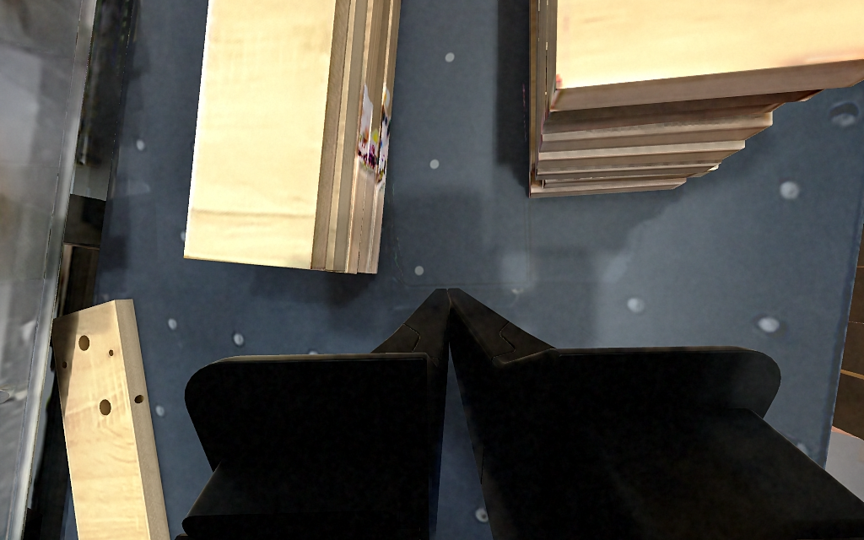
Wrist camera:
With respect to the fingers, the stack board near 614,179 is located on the right.
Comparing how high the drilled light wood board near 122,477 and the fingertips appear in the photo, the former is lower.
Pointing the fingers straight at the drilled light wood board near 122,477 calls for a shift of 281 millimeters to the left and 227 millimeters down.
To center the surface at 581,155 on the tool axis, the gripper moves 72 millimeters to the right and 47 millimeters up.
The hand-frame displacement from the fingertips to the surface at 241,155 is 116 millimeters to the left, 45 millimeters up and 102 millimeters forward.
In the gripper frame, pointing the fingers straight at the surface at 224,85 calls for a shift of 129 millimeters to the left and 85 millimeters up.
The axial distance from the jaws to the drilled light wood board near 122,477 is 95 millimeters.
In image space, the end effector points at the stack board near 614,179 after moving up.
